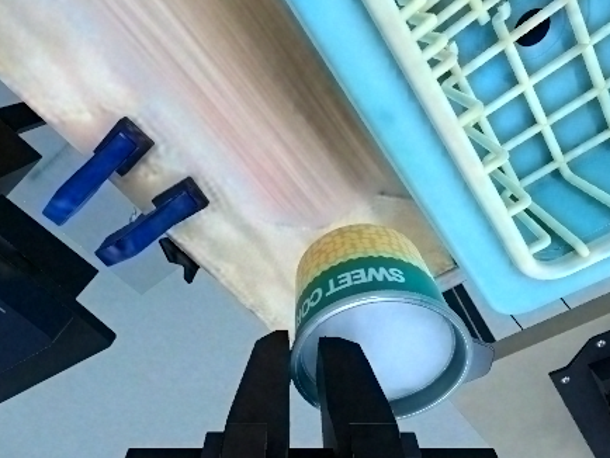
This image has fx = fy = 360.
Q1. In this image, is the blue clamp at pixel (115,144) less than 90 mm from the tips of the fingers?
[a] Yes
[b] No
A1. [b]

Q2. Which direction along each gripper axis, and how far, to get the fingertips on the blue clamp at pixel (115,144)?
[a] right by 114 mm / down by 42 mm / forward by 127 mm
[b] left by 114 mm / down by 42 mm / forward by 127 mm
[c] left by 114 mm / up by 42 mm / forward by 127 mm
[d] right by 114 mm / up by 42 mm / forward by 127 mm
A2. [c]

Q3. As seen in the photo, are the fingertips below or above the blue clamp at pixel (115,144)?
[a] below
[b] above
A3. [a]

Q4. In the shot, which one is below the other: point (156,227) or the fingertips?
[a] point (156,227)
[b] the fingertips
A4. [b]

